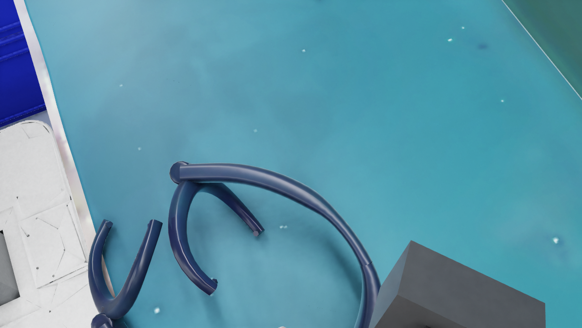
**Out of the point at column 45, row 316 and the point at column 85, row 15, which one is the farther away?**
In terms of distance to the camera, between the point at column 45, row 316 and the point at column 85, row 15 the larger belongs to the point at column 45, row 316.

**Give an estimate of the distance between the point at column 258, row 105 and the point at column 488, row 220. No need to be exact.**
distance from the point at column 258, row 105 to the point at column 488, row 220 is roughly 0.18m

**Along the viewing direction, how far away is the point at column 449, row 69? No need to be exact.**
Along the camera's viewing axis, the point at column 449, row 69 is 0.42m out.

**the camera and the point at column 299, row 108 less than 0.9m apart? Yes or no?**
yes

**Is the point at column 258, row 105 less than 0.3m away from where the picture was taken? Yes or no?**
no

**Checking: how far is the point at column 488, row 220 from my camera right now? No need to be exact.**
The distance between the lens and the point at column 488, row 220 is 0.37m.

